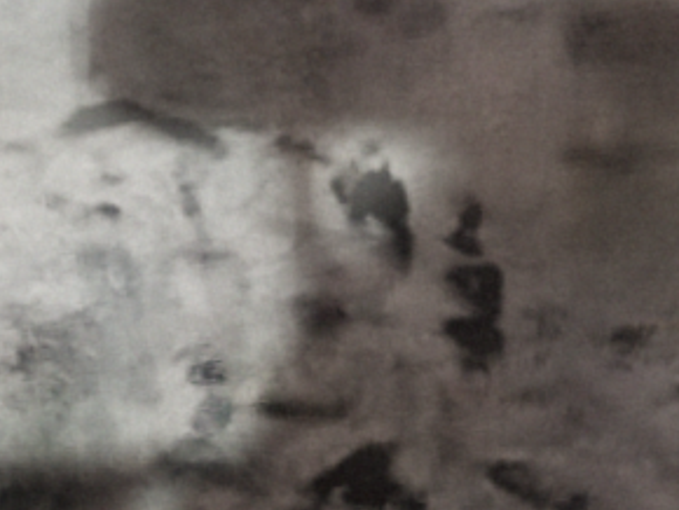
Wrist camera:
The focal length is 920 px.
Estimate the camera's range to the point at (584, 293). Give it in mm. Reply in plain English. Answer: The point at (584, 293) appears at a camera distance of 162 millimeters.
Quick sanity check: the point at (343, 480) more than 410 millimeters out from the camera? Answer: No
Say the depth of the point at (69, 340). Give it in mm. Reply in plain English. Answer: Seen from the camera, the point at (69, 340) lies at a depth of 160 millimeters.
